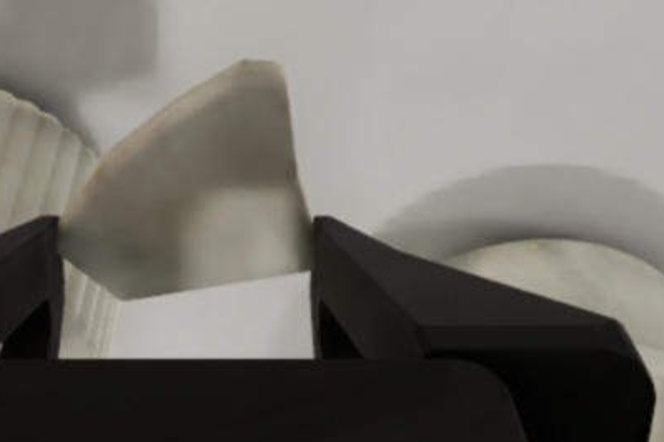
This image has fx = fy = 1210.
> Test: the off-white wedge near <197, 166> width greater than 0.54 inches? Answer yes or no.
yes
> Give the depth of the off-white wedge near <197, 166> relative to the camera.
6.5 inches
